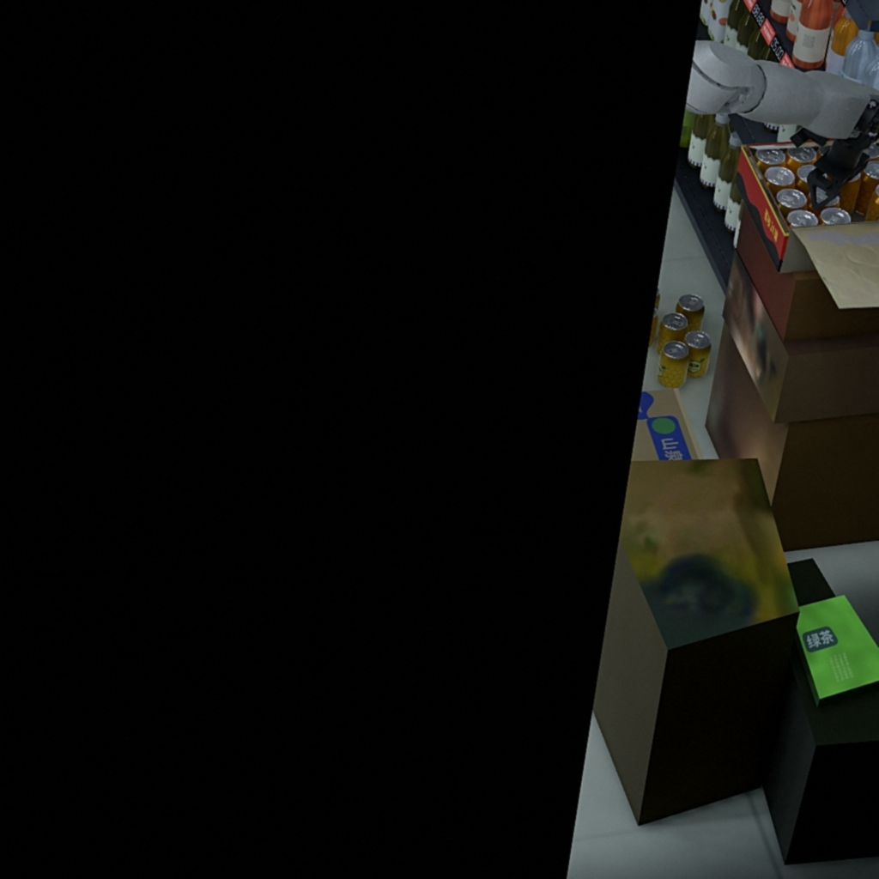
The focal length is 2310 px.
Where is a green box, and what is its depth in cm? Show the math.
Pixel: (852, 654)
Edges: (801, 659), (871, 637)
Size in the image = sqrt((871 - 801)**2 + (659 - 637)**2) = 73 px
True size ~ 13.7 cm
Depth = focal length * true size / size in the image = 2310 * 13.7 / 73 = 433.5 cm
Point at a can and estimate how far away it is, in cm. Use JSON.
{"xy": [667, 378], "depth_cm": 515.9}
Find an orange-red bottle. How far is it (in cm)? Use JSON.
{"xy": [814, 31], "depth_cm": 472.0}
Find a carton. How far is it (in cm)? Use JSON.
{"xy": [817, 373], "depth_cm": 447.1}
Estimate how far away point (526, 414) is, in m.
2.89
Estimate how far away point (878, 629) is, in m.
4.69
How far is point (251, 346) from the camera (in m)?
2.72
